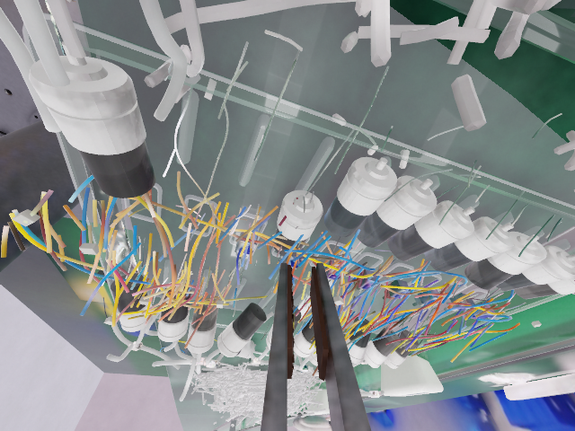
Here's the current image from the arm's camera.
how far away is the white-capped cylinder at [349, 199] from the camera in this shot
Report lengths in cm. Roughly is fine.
around 12 cm
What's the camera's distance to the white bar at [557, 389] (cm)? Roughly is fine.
around 56 cm
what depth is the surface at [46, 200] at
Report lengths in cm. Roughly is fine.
around 10 cm
